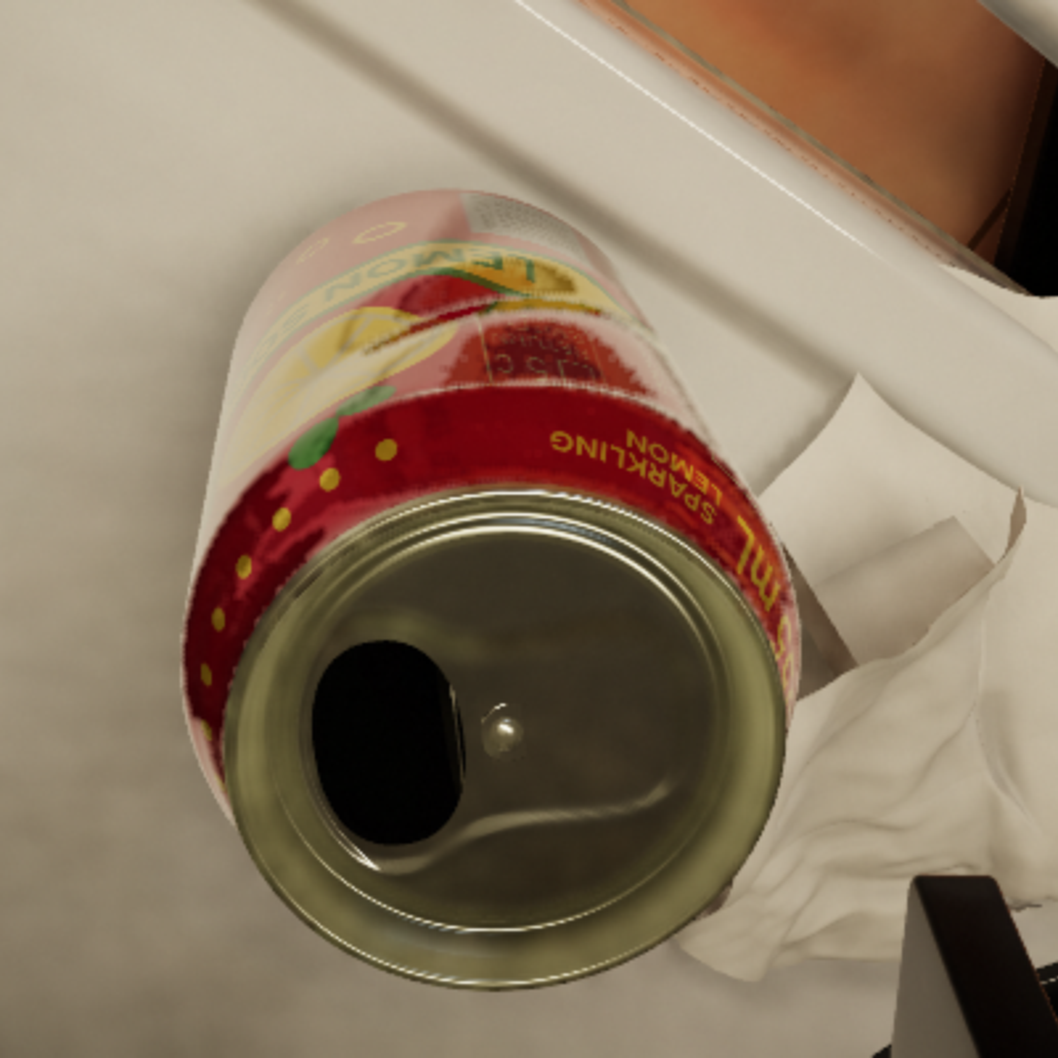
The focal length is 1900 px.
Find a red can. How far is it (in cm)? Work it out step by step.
Position in the image: (466, 638)
Endpoints: (198, 541), (801, 650)
Span in the image = sqrt((801 - 198)^2 + (650 - 541)^2) = 613 px
Real span: about 6.3 cm
Depth = focal length * real span / span in the image = 1900 * 6.3 / 613 = 19.5 cm
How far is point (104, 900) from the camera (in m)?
0.33
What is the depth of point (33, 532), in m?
0.30
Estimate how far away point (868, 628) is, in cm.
28.5
